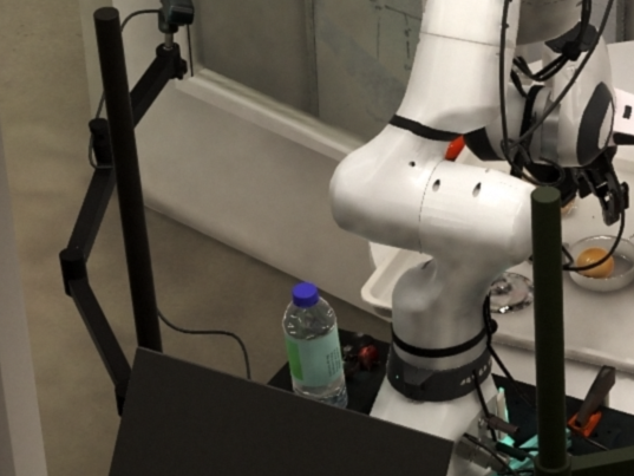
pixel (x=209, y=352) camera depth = 5.69m
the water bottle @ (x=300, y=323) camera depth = 4.10m
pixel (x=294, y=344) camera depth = 4.12m
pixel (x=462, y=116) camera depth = 3.84m
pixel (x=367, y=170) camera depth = 3.87m
